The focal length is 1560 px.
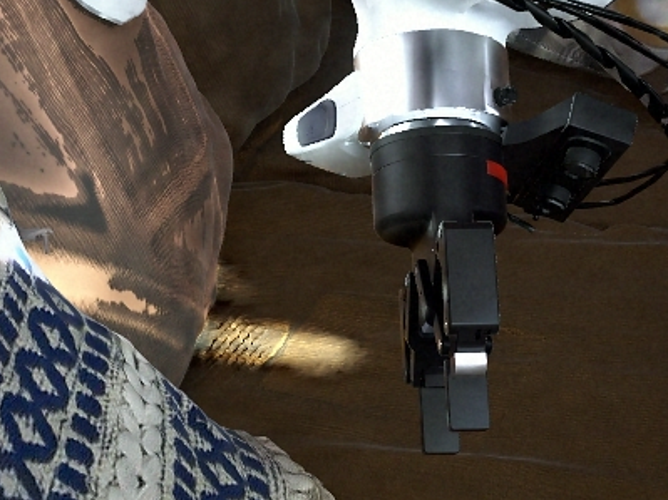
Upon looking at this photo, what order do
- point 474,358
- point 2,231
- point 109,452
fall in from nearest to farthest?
1. point 474,358
2. point 109,452
3. point 2,231

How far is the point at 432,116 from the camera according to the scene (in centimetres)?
84.6

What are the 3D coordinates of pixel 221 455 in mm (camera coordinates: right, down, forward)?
(-67, 124, 946)

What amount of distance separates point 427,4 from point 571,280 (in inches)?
19.21

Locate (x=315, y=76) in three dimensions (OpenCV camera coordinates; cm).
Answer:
(-1.9, -18.3, 164.7)

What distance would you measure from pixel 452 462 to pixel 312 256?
0.311 m

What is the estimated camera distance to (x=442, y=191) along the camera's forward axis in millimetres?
831

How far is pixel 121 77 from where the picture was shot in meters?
1.154

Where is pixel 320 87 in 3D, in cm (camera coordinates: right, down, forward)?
(-1.4, -16.8, 162.5)

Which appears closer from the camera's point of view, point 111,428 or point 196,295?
point 111,428

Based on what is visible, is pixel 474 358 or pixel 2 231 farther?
pixel 2 231

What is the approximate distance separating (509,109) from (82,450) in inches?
11.69

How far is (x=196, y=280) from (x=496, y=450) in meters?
0.283

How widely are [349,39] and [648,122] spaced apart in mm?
361

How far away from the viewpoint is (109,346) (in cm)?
92.8

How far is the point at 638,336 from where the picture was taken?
120.6 centimetres

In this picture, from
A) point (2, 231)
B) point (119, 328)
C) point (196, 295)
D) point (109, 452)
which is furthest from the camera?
point (196, 295)

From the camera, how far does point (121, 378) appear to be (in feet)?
2.987

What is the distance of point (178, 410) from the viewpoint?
95.0 cm

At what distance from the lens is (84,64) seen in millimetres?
1131

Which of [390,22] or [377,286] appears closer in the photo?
[390,22]

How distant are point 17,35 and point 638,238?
57.1 centimetres

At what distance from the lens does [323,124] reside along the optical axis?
88.8cm
